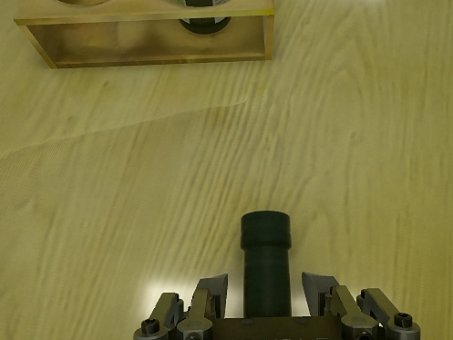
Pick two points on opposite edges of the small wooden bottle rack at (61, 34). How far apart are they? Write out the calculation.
Physical size ≈ 17.9 cm
Edges: (13, 16), (274, 16)
Size in the image = 274 − 13 = 261 px
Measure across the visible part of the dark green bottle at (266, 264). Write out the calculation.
Physical size ≈ 2.7 cm
Edges: (243, 264), (288, 264)
Size in the image = 288 − 243 = 45 px
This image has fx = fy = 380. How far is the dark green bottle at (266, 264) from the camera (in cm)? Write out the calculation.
Distance = focal length × physical size ÷ size in the image = 380 × 2.7 ÷ 45 = 22.8 cm
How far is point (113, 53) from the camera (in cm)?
30.7
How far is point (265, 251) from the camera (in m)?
0.22
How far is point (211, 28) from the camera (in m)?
0.31
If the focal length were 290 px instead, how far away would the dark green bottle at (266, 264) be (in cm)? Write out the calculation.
Distance = focal length × physical size ÷ size in the image = 290 × 2.7 ÷ 45 = 17.4 cm
